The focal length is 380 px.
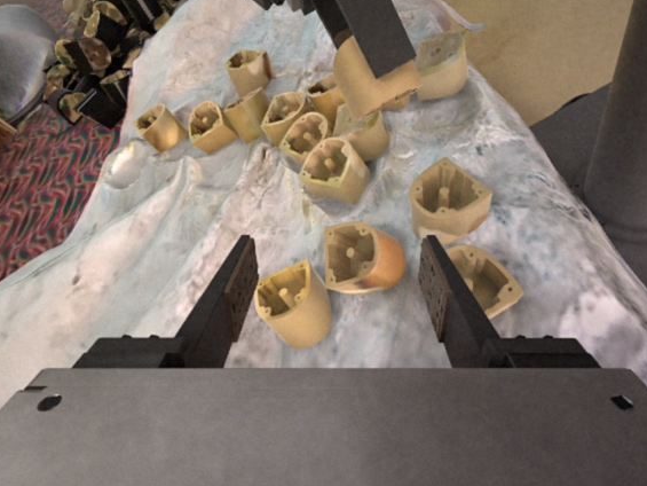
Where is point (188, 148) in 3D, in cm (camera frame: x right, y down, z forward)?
(-17.3, -12.2, 49.4)

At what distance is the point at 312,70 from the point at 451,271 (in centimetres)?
37.9

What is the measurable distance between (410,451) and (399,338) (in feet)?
0.645

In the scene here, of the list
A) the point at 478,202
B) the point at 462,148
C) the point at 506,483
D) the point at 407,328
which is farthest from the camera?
the point at 462,148

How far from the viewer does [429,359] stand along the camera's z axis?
0.250 m

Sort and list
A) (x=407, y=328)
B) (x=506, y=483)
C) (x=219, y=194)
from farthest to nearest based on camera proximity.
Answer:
(x=219, y=194) → (x=407, y=328) → (x=506, y=483)

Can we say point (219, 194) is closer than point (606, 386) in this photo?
No

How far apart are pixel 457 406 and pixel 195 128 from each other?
44.3cm

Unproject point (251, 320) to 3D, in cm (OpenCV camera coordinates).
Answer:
(-5.8, 6.3, 31.5)

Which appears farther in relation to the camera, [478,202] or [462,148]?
[462,148]

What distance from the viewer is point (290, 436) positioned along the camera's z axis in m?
0.079

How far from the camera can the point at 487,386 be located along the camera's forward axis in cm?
8.8

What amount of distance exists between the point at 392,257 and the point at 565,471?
20.1cm

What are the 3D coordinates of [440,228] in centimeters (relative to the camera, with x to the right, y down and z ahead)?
(8.1, -1.0, 26.0)

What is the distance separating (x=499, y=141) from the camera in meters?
0.313

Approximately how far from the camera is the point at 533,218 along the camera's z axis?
263 millimetres

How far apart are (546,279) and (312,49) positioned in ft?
1.214

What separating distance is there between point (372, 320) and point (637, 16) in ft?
1.440

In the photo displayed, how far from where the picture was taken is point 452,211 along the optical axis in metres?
0.250

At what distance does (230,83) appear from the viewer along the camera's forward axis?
510 mm

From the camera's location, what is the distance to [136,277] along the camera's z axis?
1.310 ft

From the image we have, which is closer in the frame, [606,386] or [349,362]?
[606,386]

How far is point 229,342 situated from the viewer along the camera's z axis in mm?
151
